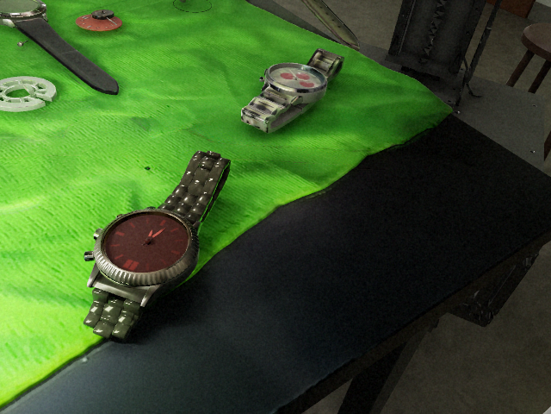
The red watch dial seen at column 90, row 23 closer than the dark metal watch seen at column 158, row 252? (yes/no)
no
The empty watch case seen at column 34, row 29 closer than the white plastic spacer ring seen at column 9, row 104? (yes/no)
no
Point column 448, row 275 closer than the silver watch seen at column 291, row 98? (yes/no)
yes
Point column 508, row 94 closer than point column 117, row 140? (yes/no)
no
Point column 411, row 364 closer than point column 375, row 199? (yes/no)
no
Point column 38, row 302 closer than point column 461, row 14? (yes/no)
yes
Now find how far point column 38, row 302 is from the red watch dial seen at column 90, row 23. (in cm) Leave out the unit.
26.4
